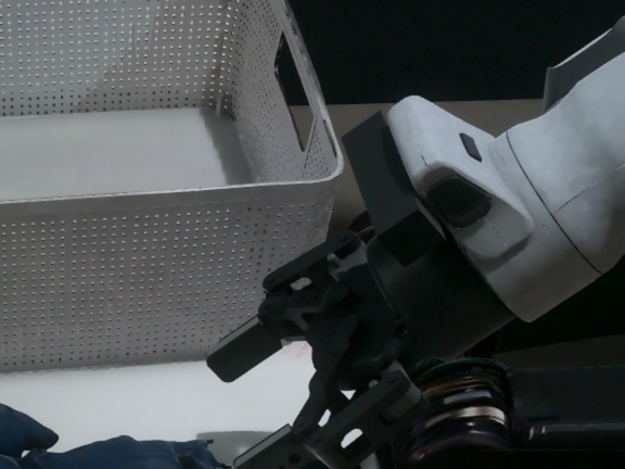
1. What's the camera's distance to point <15, 104> in feet? Tell me briefly.
Close to 5.9 ft.
2. what depth is point <464, 330> at
Answer in feet. Tell me briefly.
4.6 ft.
3. Is point <372, 283> or point <342, 26> the nearer one? Tell me briefly.
The nearer one is point <372, 283>.
